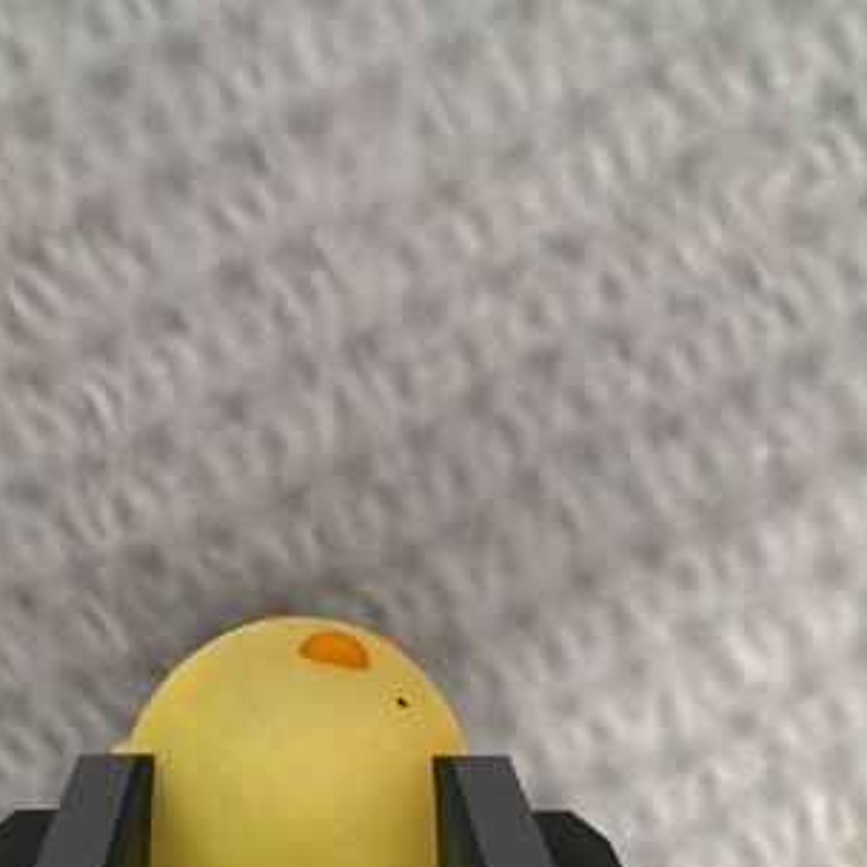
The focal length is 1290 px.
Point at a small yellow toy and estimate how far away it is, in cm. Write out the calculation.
Location: (329, 791)
Opposite edges: (151, 855), (435, 798)
Size in the image = sqrt((435 - 151)^2 + (855 - 798)^2) = 290 px
Real size: about 2.4 cm
Distance from the camera = focal length * real size / size in the image = 1290 * 2.4 / 290 = 10.7 cm
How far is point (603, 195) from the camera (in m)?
0.13
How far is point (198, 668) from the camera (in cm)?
11.8
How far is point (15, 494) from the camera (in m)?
0.14
